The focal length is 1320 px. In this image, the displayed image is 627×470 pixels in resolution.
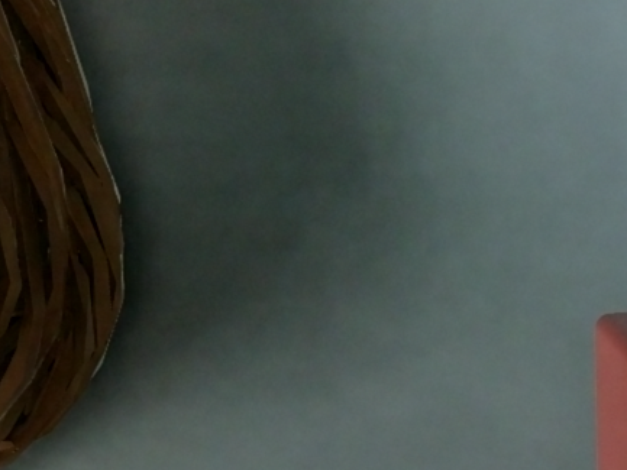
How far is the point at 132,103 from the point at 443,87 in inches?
2.02

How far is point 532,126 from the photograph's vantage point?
21.4cm

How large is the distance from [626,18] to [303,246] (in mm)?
64

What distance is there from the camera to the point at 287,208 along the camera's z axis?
0.713 ft

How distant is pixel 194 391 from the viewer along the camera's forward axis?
0.724ft

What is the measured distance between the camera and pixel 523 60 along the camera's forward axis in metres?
0.213

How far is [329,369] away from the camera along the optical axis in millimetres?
219

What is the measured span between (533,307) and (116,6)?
8.4 centimetres

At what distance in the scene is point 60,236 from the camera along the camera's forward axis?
0.198 metres

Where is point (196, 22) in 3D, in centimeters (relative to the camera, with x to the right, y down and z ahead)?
(-1.9, -3.5, 21.7)

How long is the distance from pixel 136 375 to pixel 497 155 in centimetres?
7.0

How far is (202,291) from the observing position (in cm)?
21.9

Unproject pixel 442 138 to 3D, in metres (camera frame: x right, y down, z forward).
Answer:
(0.021, -0.016, 0.215)

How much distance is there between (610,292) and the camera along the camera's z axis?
0.214m

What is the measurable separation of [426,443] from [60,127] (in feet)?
0.256

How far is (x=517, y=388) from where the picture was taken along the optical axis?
216 mm

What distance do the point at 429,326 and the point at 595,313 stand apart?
27 millimetres

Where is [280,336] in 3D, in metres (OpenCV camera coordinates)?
(-0.005, 0.017, 0.219)
